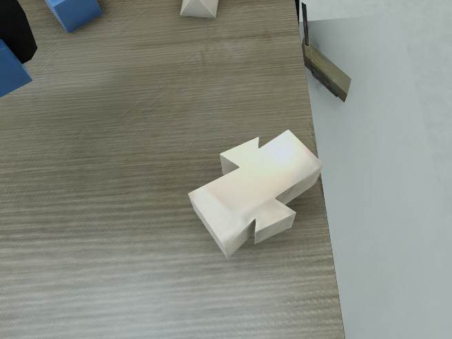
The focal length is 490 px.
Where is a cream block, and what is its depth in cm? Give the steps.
Position in the image: (285, 158)
Edges: (199, 218), (318, 159)
Span in pixels = √((318 - 199)² + (218 - 159)²) = 133 px
Actual span ≈ 6.4 cm
Depth = focal length · actual span / span in pixels = 490 · 6.4 / 133 = 23.6 cm
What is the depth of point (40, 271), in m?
0.299
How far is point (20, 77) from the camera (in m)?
0.237
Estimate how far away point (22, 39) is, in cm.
22.5
